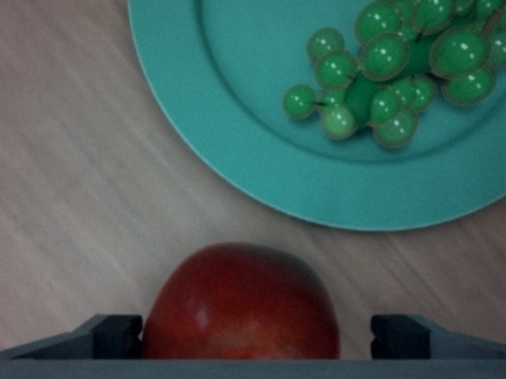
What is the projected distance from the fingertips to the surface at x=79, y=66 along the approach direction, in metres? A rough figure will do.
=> 0.05 metres.
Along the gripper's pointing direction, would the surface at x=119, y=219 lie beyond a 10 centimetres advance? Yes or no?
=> No.
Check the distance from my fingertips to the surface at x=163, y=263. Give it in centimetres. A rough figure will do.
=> 7 centimetres.
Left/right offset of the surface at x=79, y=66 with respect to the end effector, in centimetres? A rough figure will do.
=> Left 9 centimetres.
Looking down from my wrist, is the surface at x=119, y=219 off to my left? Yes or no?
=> Yes.
